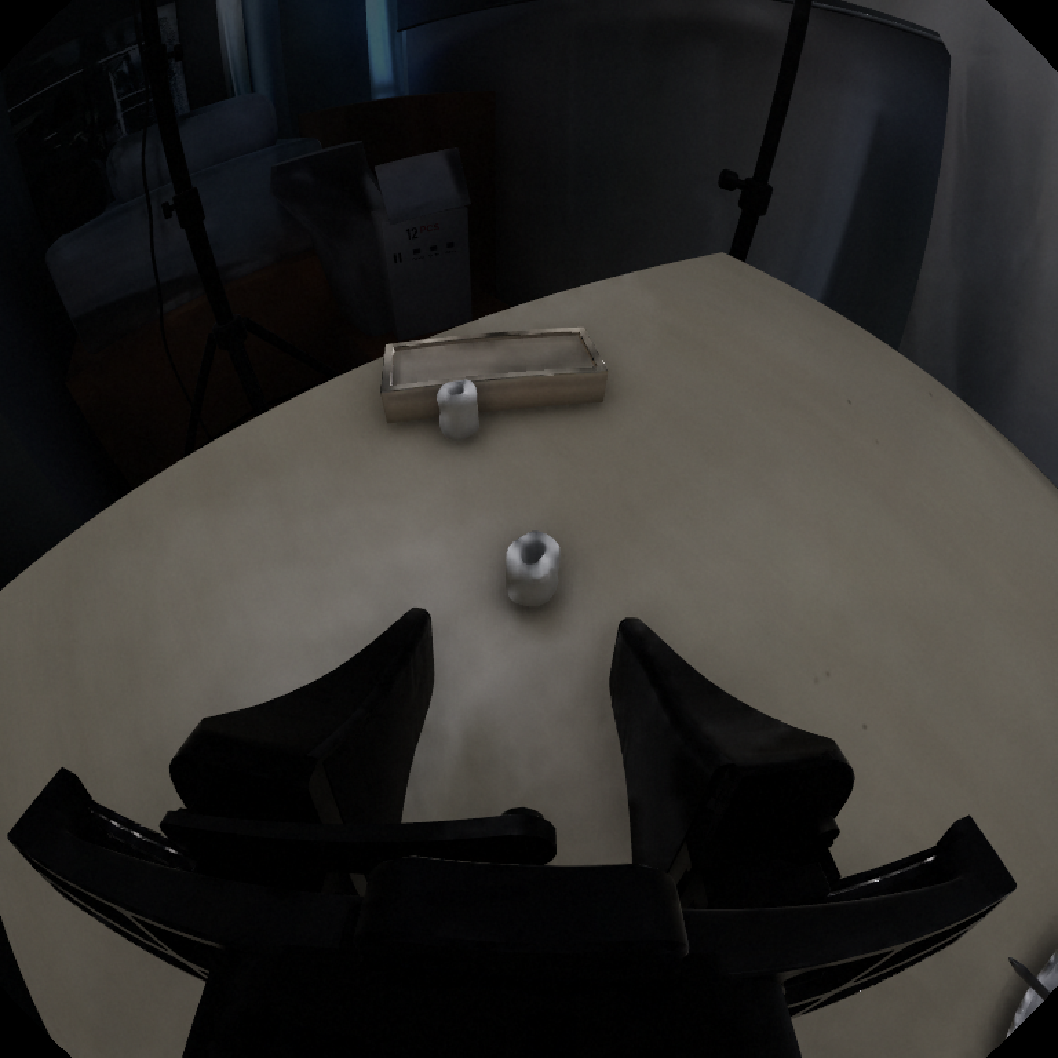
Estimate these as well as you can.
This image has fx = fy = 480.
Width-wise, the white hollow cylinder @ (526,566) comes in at 17 mm.
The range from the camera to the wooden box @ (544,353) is 239 mm.
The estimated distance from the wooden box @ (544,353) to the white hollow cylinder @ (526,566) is 136 mm.
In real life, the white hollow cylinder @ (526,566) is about 26 mm long.
